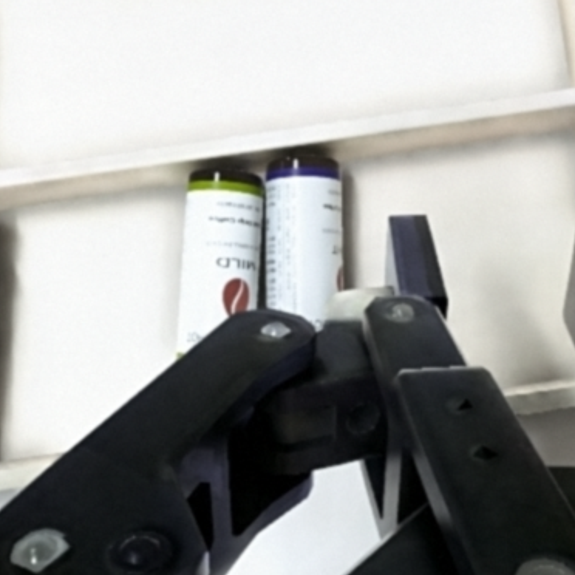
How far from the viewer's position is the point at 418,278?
141 millimetres

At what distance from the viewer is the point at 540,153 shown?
0.292 meters

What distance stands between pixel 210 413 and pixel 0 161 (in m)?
0.218

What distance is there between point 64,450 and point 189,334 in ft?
0.204

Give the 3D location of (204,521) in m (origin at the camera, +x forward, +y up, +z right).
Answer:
(0.110, -0.029, -0.010)

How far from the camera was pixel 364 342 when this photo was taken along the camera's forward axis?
13.0 cm

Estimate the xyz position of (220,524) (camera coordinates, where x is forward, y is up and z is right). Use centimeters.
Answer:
(11.2, -3.0, -0.9)

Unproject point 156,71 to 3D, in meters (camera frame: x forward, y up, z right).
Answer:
(0.298, 0.071, -0.043)

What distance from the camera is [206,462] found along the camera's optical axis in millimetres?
104

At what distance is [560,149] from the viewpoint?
29.2 centimetres

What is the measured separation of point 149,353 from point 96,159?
64mm

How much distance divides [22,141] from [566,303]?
196 millimetres

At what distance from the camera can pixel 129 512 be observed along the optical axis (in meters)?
0.089

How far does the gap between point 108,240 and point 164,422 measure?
0.652 ft

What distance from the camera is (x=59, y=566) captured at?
0.082 m

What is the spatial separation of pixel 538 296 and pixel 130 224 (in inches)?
5.36

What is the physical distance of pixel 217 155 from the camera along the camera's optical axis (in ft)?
0.884

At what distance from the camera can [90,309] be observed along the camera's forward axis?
293 millimetres
